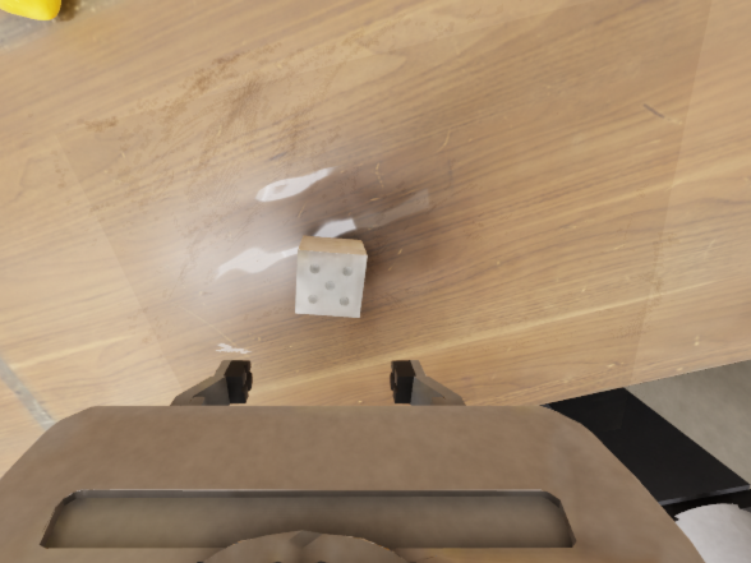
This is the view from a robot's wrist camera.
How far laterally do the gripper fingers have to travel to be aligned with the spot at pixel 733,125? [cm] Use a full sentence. Measured sideways from the fingers, the position of the spot at pixel 733,125 is 32.7 centimetres right.
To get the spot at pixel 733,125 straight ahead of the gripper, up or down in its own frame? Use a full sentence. In the gripper frame, pointing straight at the spot at pixel 733,125 requires the gripper to move up.
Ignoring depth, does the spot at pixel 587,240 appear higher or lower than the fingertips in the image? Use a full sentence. In the image, the spot at pixel 587,240 appears higher than the fingertips.
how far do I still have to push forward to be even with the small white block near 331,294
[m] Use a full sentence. Along where the gripper points, the separation between its tips and the small white block near 331,294 is 0.085 metres.
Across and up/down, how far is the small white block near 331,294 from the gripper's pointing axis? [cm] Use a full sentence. To center the small white block near 331,294 on the tool axis, the gripper moves 0.6 centimetres right and 1.2 centimetres up.
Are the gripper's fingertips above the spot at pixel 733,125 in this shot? No.
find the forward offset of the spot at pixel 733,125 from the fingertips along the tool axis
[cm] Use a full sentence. Measured along the approach axis, the fingertips are short of the spot at pixel 733,125 by 14.1 centimetres.
